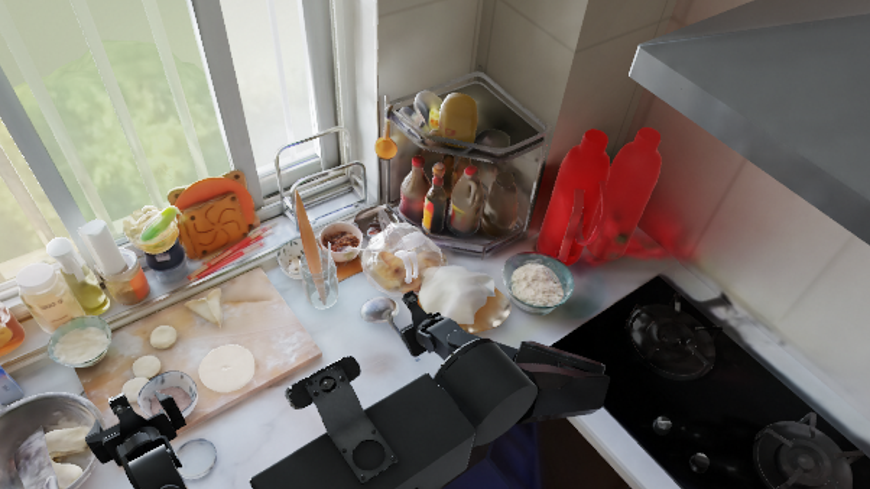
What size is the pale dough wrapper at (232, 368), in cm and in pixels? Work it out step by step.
Actual size ≈ 12.0 cm
Opposite edges: (199, 368), (253, 368)
Size in the image = 253 - 199 = 54 px
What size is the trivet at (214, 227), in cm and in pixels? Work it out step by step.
Actual size ≈ 13.0 cm
Opposite edges: (190, 237), (241, 218)
Size in the image = sqrt((241 - 190)^2 + (237 - 218)^2) = 54 px
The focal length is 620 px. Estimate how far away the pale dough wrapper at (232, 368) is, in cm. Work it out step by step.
Distance from the camera = focal length * actual size / size in the image = 620 * 12.0 / 54 = 137.8 cm
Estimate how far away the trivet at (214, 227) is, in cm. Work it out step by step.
Distance from the camera = focal length * actual size / size in the image = 620 * 13.0 / 54 = 149.3 cm
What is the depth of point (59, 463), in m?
1.25
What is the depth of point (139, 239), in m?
1.42
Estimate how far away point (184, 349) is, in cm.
143.7
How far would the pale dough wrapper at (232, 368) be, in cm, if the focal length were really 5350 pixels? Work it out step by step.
Distance from the camera = focal length * actual size / size in the image = 5350 * 12.0 / 54 = 1188.9 cm
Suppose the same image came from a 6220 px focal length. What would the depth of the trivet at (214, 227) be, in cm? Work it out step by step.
Distance from the camera = focal length * actual size / size in the image = 6220 * 13.0 / 54 = 1497.4 cm
